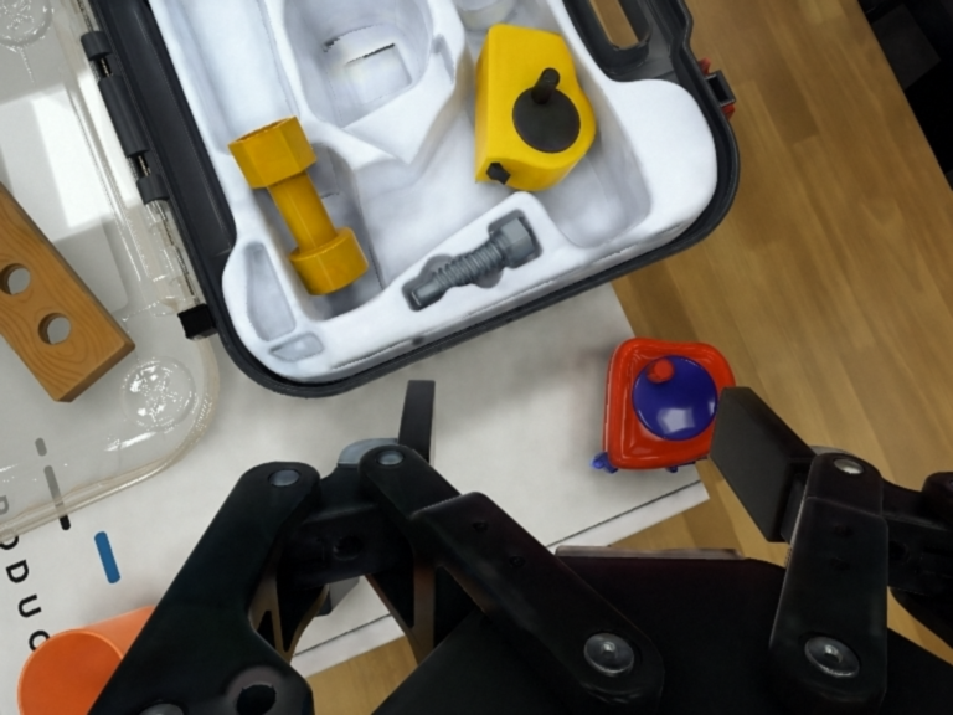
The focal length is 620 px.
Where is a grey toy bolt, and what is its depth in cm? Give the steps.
Location: (460, 272)
Edges: (415, 300), (528, 232)
Apparent span = sqrt((528 - 415)^2 + (300 - 232)^2) = 132 px
Physical span ≈ 5.2 cm
Distance = focal length * physical span / apparent span = 620 * 5.2 / 132 = 24.4 cm
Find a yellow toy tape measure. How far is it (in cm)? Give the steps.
Location: (540, 129)
Edges: (535, 29), (535, 190)
Apparent span = 190 - 29 = 161 px
Physical span ≈ 6.8 cm
Distance = focal length * physical span / apparent span = 620 * 6.8 / 161 = 26.2 cm
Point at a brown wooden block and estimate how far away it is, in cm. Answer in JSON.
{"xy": [87, 359], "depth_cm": 27.3}
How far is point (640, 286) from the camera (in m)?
0.41
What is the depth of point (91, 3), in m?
0.27
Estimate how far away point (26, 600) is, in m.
0.28
